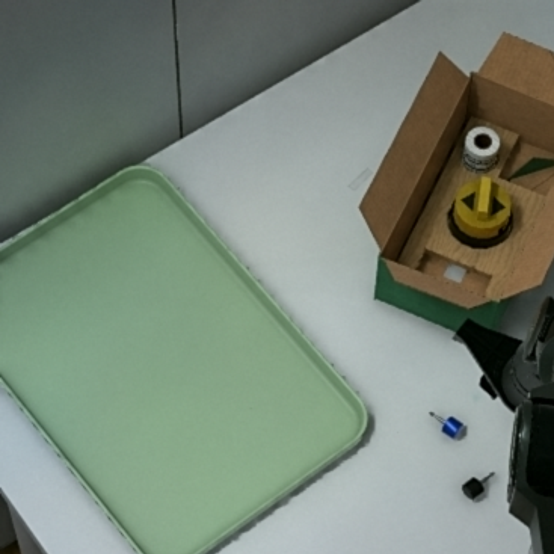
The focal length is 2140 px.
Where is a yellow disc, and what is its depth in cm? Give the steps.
Location: (491, 206)
Endpoints: (460, 230), (502, 188)
Size in pixels = sqrt((502 - 460)^2 + (230 - 188)^2) = 59 px
True size: about 5.9 cm
Distance from the camera = focal length * true size / size in pixels = 2140 * 5.9 / 59 = 214.0 cm
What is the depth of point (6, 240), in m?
2.14
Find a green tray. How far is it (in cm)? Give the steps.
Location: (104, 358)
Endpoints: (51, 448), (257, 282)
Size in pixels = sqrt((257 - 51)^2 + (448 - 282)^2) = 265 px
True size: about 26.3 cm
Distance from the camera = focal length * true size / size in pixels = 2140 * 26.3 / 265 = 212.4 cm
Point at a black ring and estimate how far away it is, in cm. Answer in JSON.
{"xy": [476, 242], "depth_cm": 212.9}
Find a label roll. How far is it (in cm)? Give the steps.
Location: (482, 162)
Endpoints: (475, 173), (486, 127)
Size in pixels = sqrt((486 - 475)^2 + (173 - 127)^2) = 47 px
True size: about 4.8 cm
Distance from the camera = focal length * true size / size in pixels = 2140 * 4.8 / 47 = 218.6 cm
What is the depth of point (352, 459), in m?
2.05
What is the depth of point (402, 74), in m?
2.25
